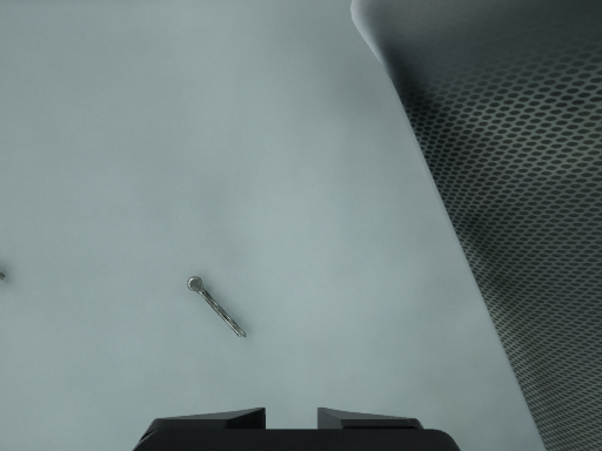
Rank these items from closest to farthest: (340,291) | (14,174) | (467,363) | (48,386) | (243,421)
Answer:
(243,421) → (14,174) → (48,386) → (340,291) → (467,363)

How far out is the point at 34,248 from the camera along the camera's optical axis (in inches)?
7.98

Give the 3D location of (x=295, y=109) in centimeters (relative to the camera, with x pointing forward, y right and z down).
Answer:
(22.6, -0.2, -5.3)

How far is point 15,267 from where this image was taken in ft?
0.66

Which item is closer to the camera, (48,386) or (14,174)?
(14,174)

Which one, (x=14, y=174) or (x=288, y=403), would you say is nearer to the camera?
(x=14, y=174)

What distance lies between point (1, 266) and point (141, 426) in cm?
9.7

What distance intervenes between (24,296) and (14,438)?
2.57 inches

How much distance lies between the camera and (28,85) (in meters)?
0.19

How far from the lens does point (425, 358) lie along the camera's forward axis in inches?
11.04

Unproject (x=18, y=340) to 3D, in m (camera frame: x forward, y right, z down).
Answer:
(0.208, -0.119, 0.048)

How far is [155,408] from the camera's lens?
23.4cm

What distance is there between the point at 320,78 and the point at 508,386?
0.723 ft

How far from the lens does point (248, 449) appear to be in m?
0.10

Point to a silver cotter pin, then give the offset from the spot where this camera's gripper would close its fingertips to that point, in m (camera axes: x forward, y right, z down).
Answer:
(231, 324), offset (0.048, -0.029, -0.028)

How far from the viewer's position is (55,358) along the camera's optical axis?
215mm

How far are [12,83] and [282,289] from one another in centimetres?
14.2

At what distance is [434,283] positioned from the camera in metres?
0.27
